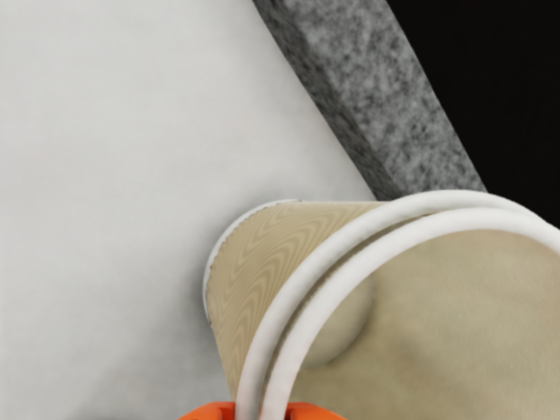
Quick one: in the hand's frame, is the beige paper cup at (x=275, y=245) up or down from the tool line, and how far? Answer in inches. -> up: 1.1 inches
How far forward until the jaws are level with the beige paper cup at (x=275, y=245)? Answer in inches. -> 1.1 inches
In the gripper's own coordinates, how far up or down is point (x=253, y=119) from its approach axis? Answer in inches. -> up: 2.0 inches
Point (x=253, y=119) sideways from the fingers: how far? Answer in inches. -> left: 0.7 inches
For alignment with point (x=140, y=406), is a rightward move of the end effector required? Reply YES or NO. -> NO
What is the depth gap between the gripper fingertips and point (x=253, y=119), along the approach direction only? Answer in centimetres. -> 8.9 centimetres
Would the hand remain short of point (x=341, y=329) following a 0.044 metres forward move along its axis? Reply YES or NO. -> YES
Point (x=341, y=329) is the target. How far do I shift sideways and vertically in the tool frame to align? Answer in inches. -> right: 0.3 inches, down: 0.5 inches
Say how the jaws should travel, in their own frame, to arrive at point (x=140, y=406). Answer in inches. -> left: 2.1 inches, down: 1.3 inches, forward: 2.7 inches
